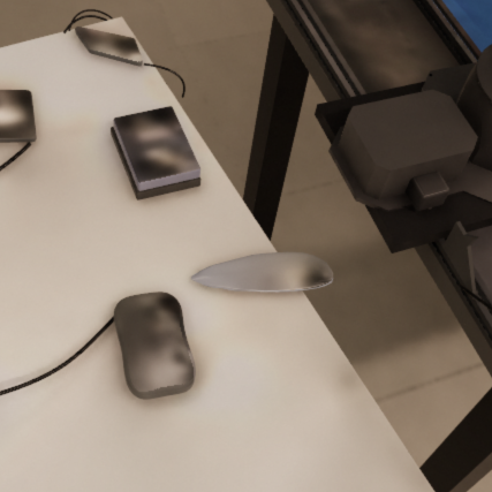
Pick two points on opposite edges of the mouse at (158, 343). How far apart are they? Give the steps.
Physical span ≈ 5.7 cm
Opposite edges: (121, 351), (186, 338)
Span in pixels = √((186 − 121)² + (351 − 338)²) = 66 px
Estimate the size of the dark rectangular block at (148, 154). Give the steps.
Physical span ≈ 7.0 cm
Opposite edges: (123, 165), (187, 139)
Span in pixels = √((187 − 123)² + (165 − 139)²) = 69 px
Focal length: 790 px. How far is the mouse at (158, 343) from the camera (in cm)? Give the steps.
Distance from the camera = focal length × physical span / span in pixels = 790 × 5.7 / 66 = 68.2 cm
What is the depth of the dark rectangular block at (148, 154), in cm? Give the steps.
Distance from the camera = focal length × physical span / span in pixels = 790 × 7.0 / 69 = 80.1 cm
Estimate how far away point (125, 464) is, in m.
0.650
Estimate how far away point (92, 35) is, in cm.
89.7
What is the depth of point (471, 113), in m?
0.782
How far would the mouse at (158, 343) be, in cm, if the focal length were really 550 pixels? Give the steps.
Distance from the camera = focal length × physical span / span in pixels = 550 × 5.7 / 66 = 47.5 cm
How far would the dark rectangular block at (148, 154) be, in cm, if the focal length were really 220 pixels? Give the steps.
Distance from the camera = focal length × physical span / span in pixels = 220 × 7.0 / 69 = 22.3 cm
